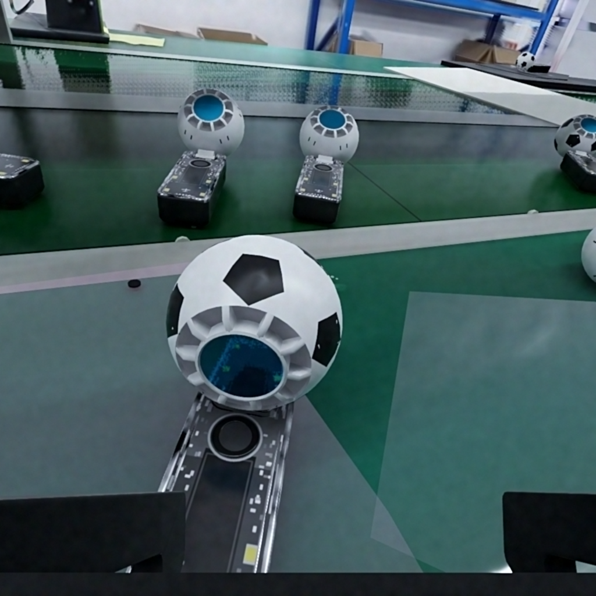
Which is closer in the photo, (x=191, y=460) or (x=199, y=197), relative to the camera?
(x=191, y=460)

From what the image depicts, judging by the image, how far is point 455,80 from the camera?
3.915 ft

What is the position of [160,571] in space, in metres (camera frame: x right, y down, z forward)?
(-0.025, 0.049, 0.072)

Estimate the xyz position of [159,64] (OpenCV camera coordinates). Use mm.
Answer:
(-290, -487, 839)

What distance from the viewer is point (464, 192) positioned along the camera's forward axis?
0.486 metres

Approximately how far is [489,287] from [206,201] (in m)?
0.234

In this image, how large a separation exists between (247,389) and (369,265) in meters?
0.205

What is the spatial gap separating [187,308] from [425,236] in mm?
297

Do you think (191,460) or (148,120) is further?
(148,120)

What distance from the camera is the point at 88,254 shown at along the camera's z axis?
0.919 feet

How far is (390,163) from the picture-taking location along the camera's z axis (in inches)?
21.09

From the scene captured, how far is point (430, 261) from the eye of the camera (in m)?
0.338

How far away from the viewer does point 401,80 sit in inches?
44.19

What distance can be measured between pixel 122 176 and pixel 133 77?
0.449 meters

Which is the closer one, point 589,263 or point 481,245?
point 589,263

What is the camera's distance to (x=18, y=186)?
0.309m

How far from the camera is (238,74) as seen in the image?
87.0 centimetres

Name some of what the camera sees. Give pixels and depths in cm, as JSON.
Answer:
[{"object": "board", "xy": [531, 101], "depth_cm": 107.1}, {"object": "ball fan", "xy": [214, 138], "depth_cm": 38.3}]
